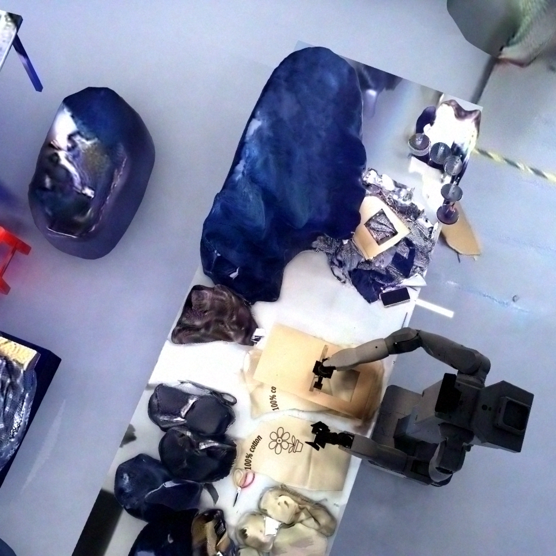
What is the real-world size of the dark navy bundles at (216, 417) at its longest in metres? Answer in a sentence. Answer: Measured end to end, the dark navy bundles at (216, 417) is approximately 0.45m.
